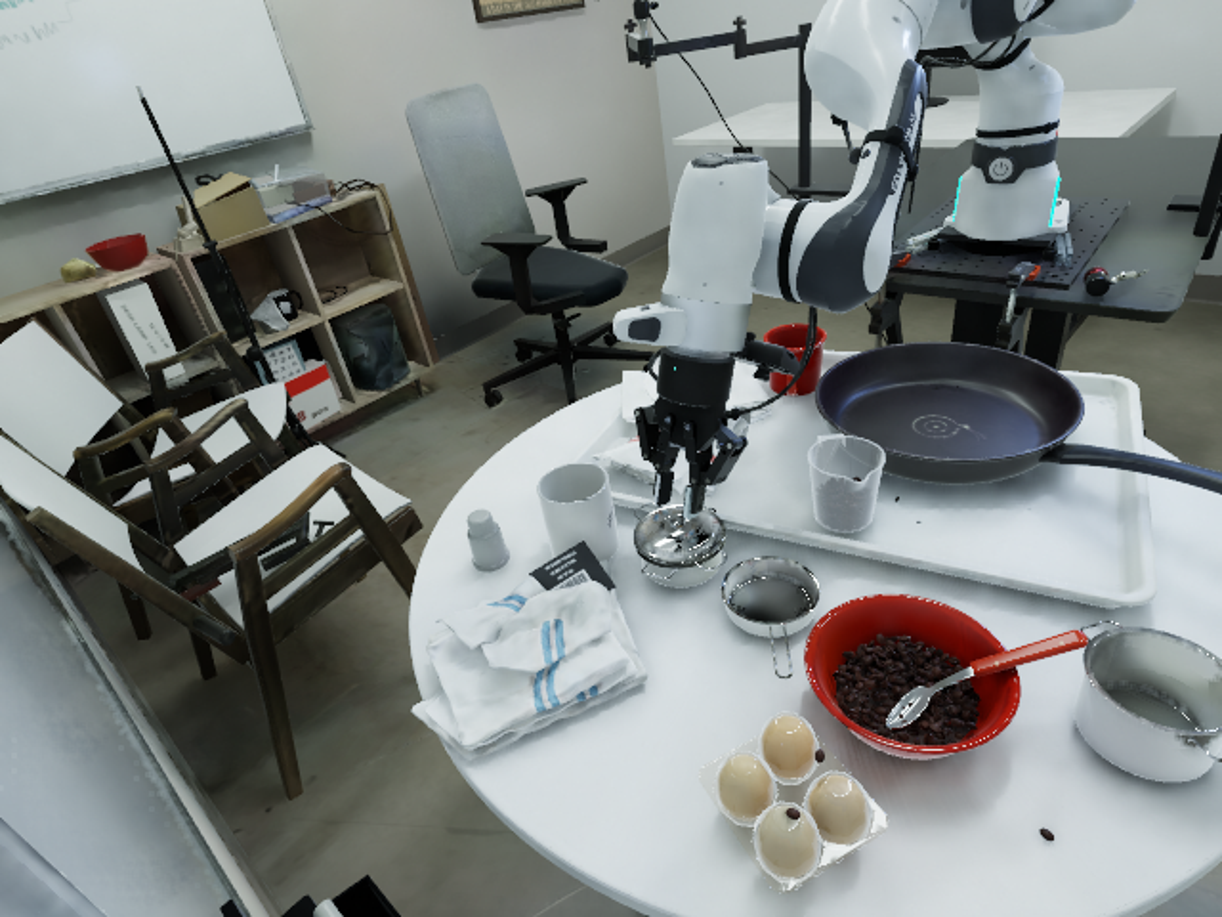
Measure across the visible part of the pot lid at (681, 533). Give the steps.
Real size ≈ 9.2 cm
Edges: (636, 533), (721, 533)
Size in the image = 721 − 636 = 85 px
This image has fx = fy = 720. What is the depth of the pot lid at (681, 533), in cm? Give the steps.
Distance from the camera = focal length × real size ÷ size in the image = 720 × 9.2 ÷ 85 = 77.9 cm
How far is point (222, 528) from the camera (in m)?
1.655
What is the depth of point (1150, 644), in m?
0.581
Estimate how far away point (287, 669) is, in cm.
180.9
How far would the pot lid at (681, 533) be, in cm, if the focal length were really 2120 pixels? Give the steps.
Distance from the camera = focal length × real size ÷ size in the image = 2120 × 9.2 ÷ 85 = 229.5 cm
